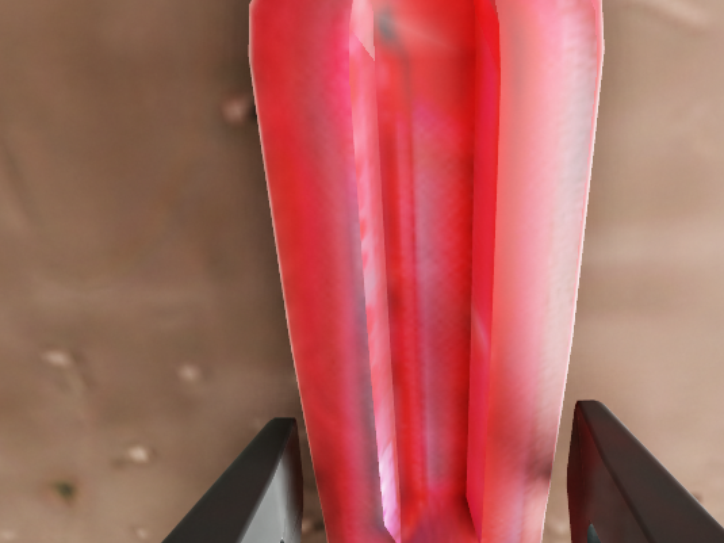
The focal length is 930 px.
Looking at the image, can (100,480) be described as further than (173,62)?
Yes

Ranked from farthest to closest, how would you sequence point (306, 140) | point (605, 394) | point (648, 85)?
point (605, 394), point (648, 85), point (306, 140)

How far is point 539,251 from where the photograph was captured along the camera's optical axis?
0.264ft

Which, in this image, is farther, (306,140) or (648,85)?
(648,85)

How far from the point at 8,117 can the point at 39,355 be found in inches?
1.34

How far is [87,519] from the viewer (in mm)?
142

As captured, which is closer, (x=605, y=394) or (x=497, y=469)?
(x=497, y=469)

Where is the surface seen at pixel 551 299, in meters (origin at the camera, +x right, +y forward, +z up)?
(0.017, 0.084, -0.003)

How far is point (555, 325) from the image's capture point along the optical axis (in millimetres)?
86

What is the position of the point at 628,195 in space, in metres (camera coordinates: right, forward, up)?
(0.031, 0.106, 0.009)

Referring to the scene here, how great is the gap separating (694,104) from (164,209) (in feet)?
0.202

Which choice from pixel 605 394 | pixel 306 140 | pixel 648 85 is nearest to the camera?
pixel 306 140

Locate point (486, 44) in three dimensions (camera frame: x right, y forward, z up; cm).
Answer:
(1.0, 7.2, 1.8)

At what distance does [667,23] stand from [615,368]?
1.80 inches

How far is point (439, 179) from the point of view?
81 millimetres

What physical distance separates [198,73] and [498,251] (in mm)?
41

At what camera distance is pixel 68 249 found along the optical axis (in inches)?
4.52

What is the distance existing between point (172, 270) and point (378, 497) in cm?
3.9

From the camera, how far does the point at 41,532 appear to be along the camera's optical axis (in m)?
0.144

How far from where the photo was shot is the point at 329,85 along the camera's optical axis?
73 mm

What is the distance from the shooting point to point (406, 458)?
10.1cm

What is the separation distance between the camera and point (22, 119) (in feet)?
0.347

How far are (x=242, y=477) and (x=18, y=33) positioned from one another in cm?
5.3
